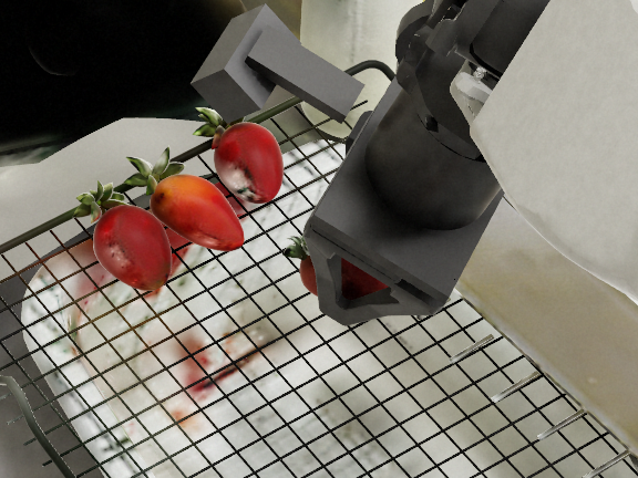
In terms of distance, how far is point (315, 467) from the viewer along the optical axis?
1495mm

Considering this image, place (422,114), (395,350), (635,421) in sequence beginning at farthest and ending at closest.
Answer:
(395,350)
(635,421)
(422,114)

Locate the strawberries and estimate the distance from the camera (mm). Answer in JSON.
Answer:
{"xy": [137, 247], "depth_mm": 1454}

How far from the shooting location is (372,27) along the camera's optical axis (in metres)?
1.573

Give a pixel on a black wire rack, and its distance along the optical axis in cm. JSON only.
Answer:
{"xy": [39, 434], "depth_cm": 140.8}

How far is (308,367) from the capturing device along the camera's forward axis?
1532 mm

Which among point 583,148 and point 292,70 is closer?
point 583,148

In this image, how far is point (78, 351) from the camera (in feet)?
4.903

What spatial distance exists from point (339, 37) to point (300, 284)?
0.127m

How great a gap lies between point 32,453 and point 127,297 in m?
0.085

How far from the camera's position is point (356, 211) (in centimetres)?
132.5

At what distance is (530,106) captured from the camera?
1.178 meters

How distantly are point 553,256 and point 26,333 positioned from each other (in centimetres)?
24.4

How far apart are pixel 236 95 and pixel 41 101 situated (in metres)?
0.297

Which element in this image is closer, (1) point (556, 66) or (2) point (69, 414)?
(1) point (556, 66)

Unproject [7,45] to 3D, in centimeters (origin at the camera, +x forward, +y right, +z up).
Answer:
(159.9, -15.5, 9.6)

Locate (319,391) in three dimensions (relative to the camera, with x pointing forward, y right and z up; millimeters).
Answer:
(1524, 0, -72)

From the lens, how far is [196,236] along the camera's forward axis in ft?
4.837

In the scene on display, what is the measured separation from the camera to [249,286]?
5.049 ft
